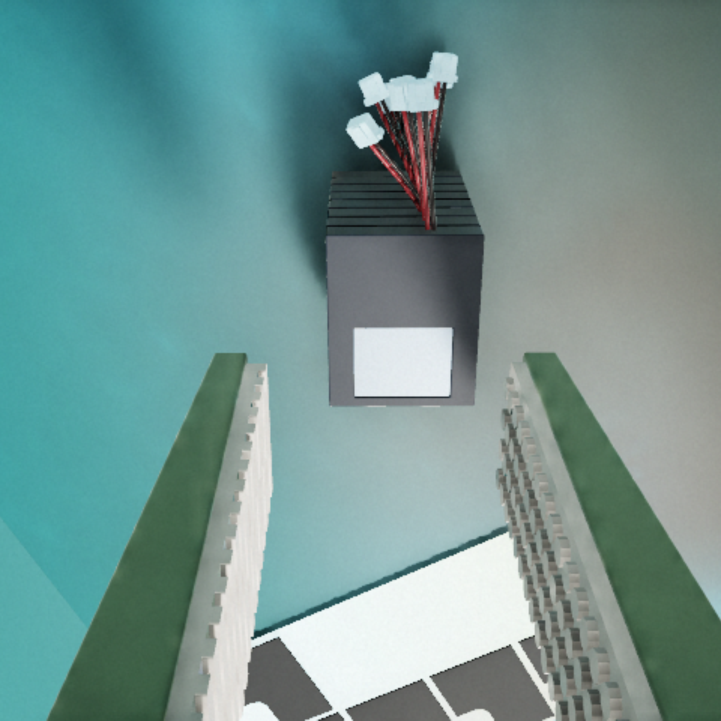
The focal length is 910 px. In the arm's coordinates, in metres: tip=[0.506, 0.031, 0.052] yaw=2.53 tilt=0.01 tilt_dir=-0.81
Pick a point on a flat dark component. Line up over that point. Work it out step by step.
Flat dark component: at (386, 289)
Where the gripper would land: (381, 371)
Error right in the picture ~ 0.000 m
Error up in the picture ~ 0.015 m
Picture right, in the arm's axes = (cos(yaw), sin(yaw)) = (cos(2.53), sin(2.53)) = (-0.819, 0.574)
Picture up, in the arm's axes = (-sin(yaw), cos(yaw)) = (-0.574, -0.819)
Move = error right * picture right + error up * picture up = 0.000 * (-0.819, 0.574) + 0.015 * (-0.574, -0.819) = (-0.009, -0.012) m
Target = tip + move = (0.506, 0.031) + (-0.009, -0.012) = (0.497, 0.019) m
Distance to move = sqrt((-0.009)**2 + (-0.012)**2) = 0.015 m
Already lined up (within 0.02 m)? 0.015 < 0.02, so yes
